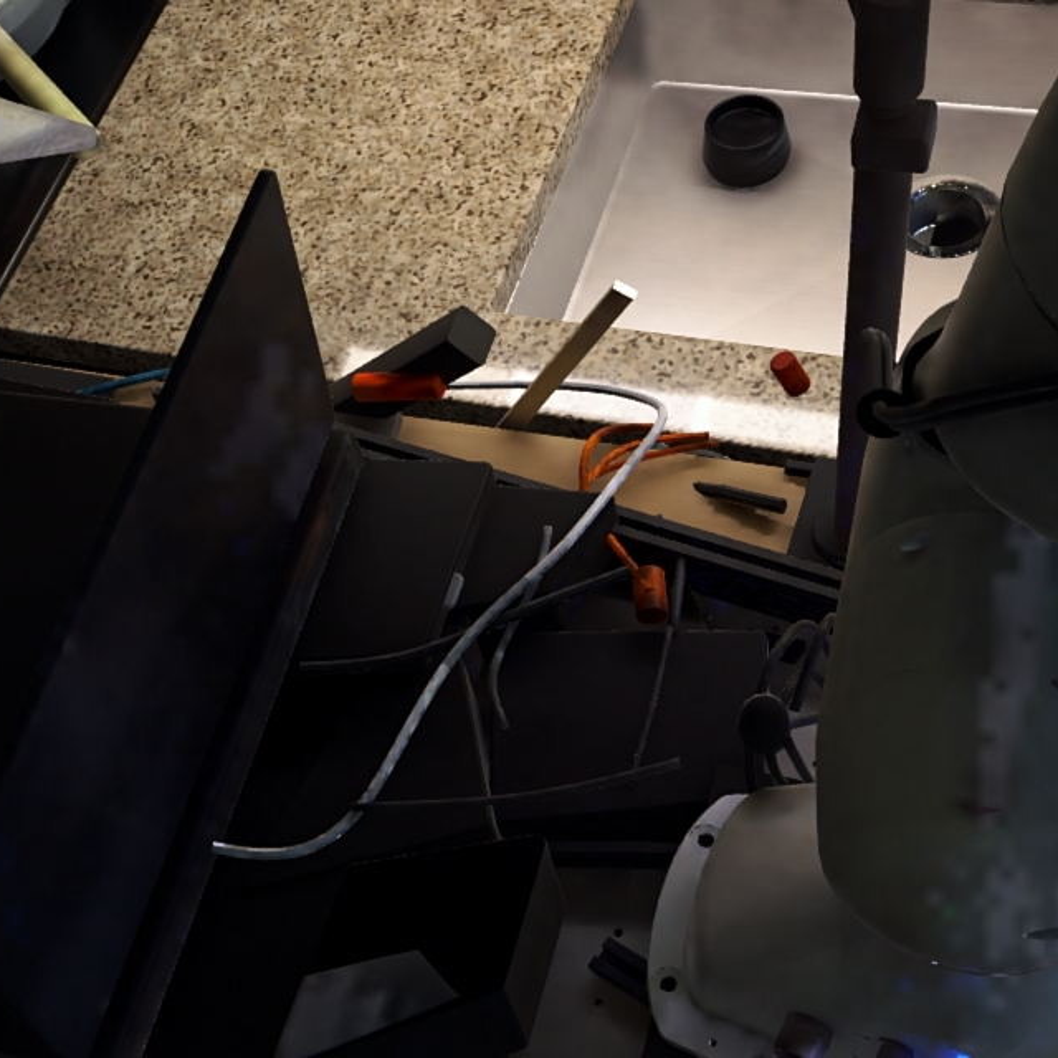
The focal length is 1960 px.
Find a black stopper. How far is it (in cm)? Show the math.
Position in the image: (759, 131)
Edges: (746, 94), (746, 188)
Size in pixels = 188 - 94 = 94 px
True size ≈ 7.8 cm
Depth = focal length × true size / size in pixels = 1960 × 7.8 / 94 = 162.6 cm
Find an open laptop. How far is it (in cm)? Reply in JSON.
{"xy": [42, 680], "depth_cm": 79.3}
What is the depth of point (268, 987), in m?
1.018
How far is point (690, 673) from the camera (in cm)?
108.5
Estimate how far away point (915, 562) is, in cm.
63.9
